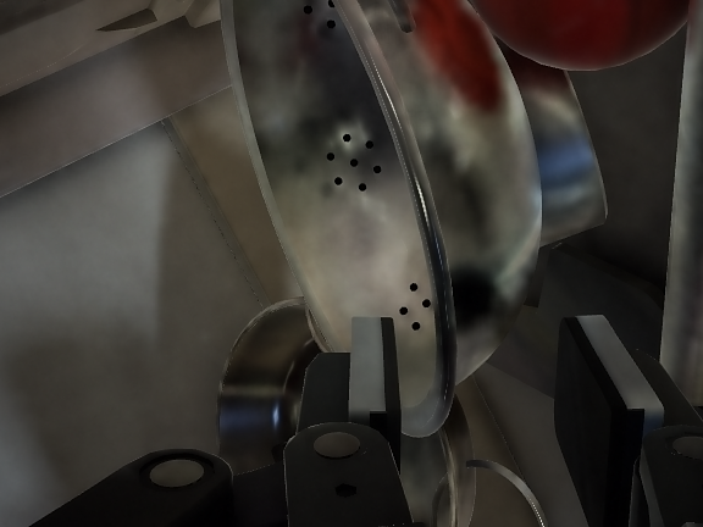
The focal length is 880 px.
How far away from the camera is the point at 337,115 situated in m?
0.205

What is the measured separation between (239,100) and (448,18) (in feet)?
0.266

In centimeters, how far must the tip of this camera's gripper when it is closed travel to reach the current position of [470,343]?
0.6

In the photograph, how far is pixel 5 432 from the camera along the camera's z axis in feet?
0.882

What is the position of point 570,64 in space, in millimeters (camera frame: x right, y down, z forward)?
(33, -30, 131)

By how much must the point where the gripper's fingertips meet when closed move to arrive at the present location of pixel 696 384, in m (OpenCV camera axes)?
(0.039, 0.005, 0.007)

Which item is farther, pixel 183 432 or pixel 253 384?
pixel 183 432

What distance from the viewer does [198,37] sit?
28.0 centimetres

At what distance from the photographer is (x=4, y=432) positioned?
0.882 ft

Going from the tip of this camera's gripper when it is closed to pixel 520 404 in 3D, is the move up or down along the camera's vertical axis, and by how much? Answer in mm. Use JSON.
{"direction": "down", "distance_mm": 31}

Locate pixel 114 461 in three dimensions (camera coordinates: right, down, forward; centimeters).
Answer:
(-7.4, 6.2, 28.0)

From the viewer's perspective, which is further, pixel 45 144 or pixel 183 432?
pixel 183 432

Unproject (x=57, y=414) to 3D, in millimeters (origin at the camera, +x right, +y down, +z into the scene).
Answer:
(-89, 46, 274)

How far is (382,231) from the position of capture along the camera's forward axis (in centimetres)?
20.7

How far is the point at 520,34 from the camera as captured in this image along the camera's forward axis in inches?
5.07

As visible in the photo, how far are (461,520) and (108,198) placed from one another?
0.493 ft

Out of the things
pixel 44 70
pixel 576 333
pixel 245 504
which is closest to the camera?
pixel 245 504

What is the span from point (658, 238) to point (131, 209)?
0.165m

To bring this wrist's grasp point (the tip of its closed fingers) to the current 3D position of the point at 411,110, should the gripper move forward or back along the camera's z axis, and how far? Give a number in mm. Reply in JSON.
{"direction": "back", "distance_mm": 22}

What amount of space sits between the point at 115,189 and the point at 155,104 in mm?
29

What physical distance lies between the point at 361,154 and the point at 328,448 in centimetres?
11.8

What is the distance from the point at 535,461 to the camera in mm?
310

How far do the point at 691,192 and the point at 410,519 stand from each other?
0.067 meters

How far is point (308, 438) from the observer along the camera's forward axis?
102mm

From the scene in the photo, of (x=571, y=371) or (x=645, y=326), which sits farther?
(x=645, y=326)

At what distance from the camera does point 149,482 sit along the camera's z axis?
9.3 centimetres

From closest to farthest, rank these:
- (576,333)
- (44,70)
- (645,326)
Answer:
1. (576,333)
2. (645,326)
3. (44,70)
